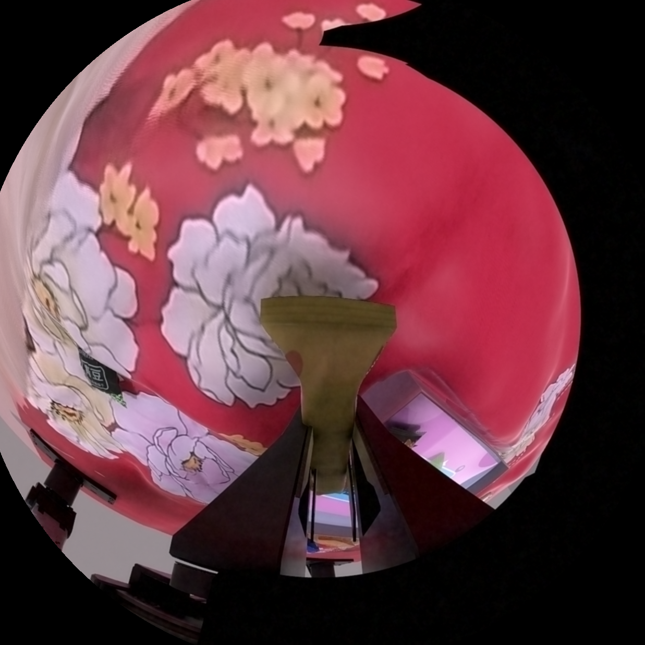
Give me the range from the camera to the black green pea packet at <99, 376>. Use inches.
4.3 inches
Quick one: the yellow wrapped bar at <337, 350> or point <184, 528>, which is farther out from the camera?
the yellow wrapped bar at <337, 350>
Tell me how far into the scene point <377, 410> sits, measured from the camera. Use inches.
5.8 inches
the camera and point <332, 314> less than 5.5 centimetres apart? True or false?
false
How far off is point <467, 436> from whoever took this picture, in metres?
0.208 metres
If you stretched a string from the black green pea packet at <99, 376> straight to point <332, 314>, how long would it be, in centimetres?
16.4 centimetres
